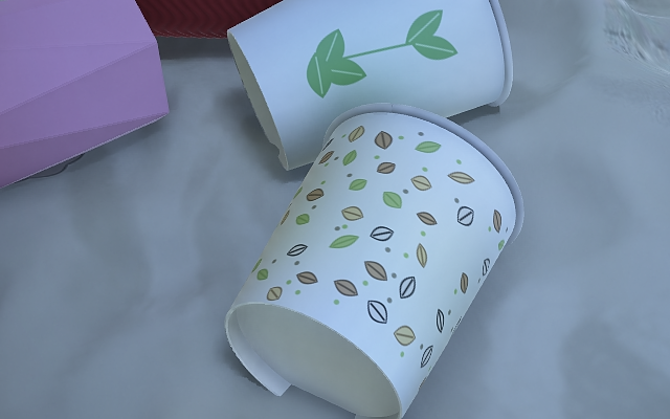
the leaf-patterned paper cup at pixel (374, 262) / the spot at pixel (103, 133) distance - 0.13m.
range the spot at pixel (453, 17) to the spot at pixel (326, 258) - 0.10m.
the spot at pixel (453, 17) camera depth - 0.28m.
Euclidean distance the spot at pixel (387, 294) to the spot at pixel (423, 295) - 0.01m.
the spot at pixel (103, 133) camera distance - 0.30m.
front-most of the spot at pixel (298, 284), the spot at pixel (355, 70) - The spot at pixel (298, 284).
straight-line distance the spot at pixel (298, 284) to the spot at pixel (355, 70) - 0.09m.
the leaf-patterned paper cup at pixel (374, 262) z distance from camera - 0.22m.
